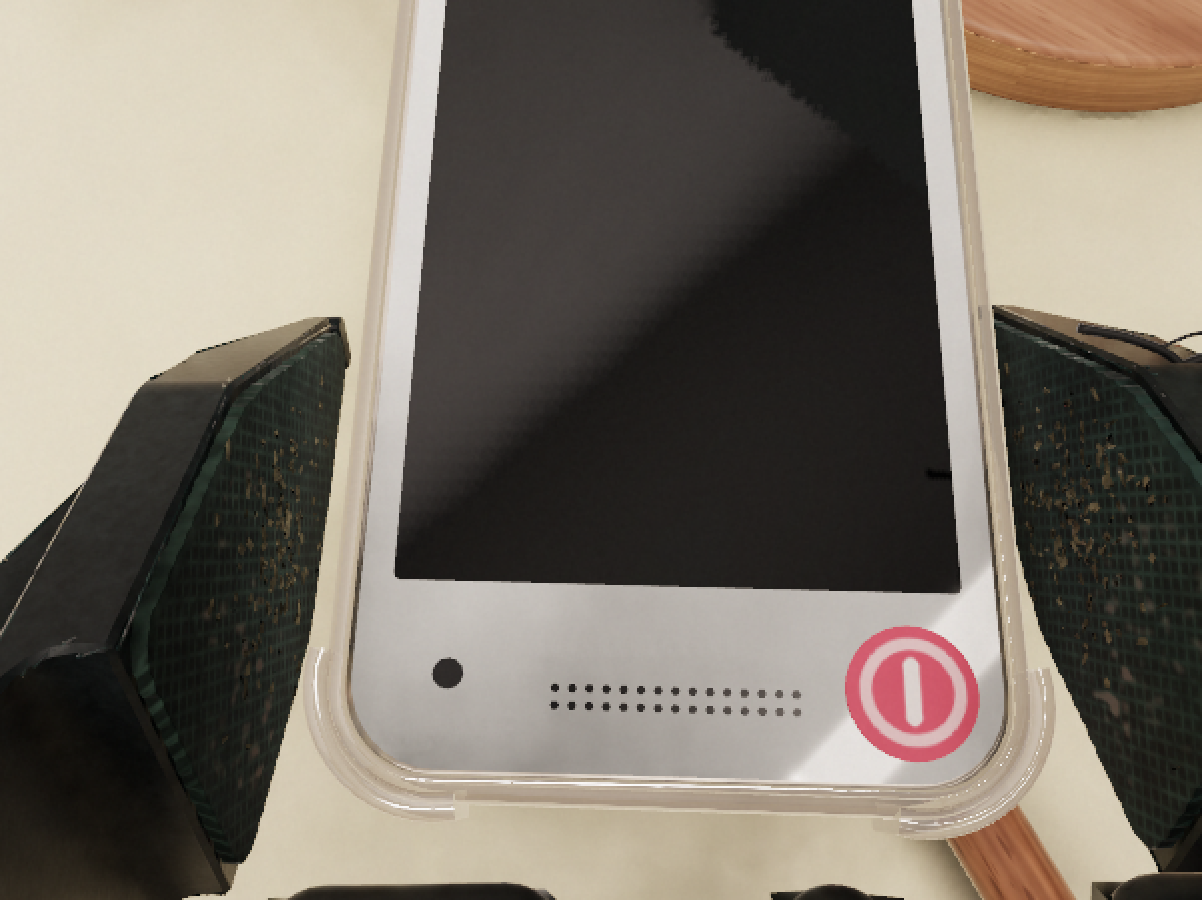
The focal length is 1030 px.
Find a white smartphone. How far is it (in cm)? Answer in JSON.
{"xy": [725, 194], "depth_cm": 10.5}
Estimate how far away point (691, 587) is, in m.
0.092
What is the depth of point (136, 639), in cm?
6.1
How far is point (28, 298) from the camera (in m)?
0.188
